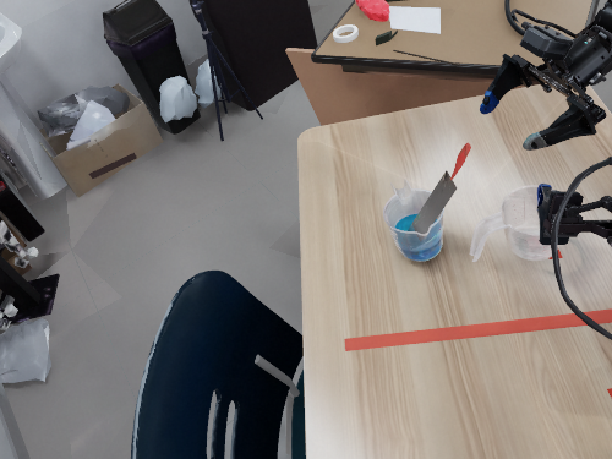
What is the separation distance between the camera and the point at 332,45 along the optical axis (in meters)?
1.335

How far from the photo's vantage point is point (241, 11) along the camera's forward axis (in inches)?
87.25

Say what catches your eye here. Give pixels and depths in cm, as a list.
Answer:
- clear beaker (408, 200): 86.1 cm
- grey metal plate (438, 194): 80.9 cm

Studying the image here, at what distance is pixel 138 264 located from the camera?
2.015 m

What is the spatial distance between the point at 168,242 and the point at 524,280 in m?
1.537

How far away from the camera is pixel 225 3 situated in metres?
2.144

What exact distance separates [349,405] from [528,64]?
0.535 metres

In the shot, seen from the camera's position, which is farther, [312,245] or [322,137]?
[322,137]

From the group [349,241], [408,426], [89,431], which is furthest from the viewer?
[89,431]

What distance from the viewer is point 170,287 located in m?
1.908

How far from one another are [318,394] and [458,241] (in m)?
0.336

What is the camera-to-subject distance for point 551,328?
2.441 feet

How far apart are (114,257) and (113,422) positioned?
27.07 inches

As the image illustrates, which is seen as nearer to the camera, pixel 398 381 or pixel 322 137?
pixel 398 381

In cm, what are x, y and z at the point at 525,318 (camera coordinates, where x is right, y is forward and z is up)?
(30.9, 76.1, -12.4)

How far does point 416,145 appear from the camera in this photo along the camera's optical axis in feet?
3.413

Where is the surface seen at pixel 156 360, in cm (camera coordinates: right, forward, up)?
(-21.8, 76.0, -18.8)

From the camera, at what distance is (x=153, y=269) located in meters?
1.982
